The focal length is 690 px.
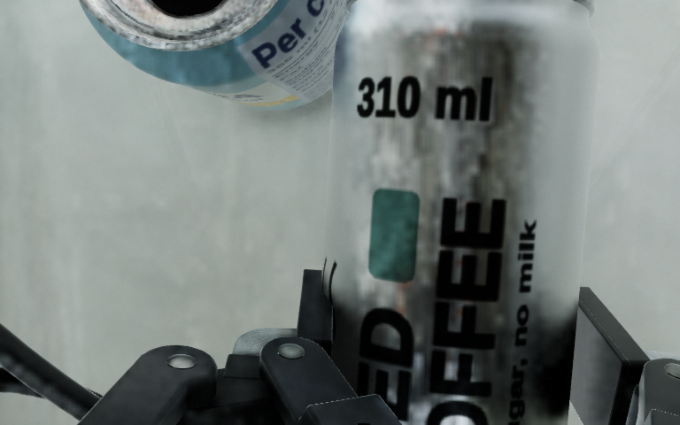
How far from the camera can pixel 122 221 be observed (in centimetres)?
27.4

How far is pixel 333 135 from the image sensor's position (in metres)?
0.15

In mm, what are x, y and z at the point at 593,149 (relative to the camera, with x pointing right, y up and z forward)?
(96, 24, 260)

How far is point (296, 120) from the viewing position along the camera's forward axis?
270 mm

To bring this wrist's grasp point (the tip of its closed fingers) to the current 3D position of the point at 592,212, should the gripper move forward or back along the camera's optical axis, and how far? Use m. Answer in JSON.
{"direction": "forward", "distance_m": 0.089}

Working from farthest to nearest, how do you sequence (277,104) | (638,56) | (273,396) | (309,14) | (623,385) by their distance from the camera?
(638,56) → (277,104) → (309,14) → (623,385) → (273,396)

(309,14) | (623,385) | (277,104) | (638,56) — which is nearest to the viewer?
(623,385)

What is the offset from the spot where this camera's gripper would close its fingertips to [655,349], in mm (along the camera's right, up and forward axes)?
(96, -27, 88)

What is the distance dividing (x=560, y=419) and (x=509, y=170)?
5.5cm

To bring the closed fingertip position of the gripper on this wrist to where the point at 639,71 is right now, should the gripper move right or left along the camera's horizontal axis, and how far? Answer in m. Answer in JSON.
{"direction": "right", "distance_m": 0.088}

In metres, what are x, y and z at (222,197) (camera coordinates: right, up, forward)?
(-0.047, 0.006, 0.275)

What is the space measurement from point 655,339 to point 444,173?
6.87 inches

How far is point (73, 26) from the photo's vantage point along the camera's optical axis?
270mm

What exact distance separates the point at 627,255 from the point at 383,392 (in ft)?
0.53

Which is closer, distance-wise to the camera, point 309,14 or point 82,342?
point 309,14

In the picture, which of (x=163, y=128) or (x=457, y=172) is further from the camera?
(x=163, y=128)

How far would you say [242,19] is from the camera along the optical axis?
0.15 metres

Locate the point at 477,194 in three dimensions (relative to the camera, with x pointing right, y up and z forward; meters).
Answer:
(0.026, 0.003, 0.128)

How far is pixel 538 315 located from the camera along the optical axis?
13.4 cm

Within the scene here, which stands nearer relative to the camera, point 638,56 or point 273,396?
point 273,396

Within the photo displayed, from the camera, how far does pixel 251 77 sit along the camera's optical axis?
0.546ft

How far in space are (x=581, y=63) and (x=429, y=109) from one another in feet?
0.10

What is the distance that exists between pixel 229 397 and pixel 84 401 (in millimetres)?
34

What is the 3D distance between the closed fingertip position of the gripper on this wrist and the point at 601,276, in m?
0.12

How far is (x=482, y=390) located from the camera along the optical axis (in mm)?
132

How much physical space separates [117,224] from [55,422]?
82 mm

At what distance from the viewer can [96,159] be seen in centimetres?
27.2
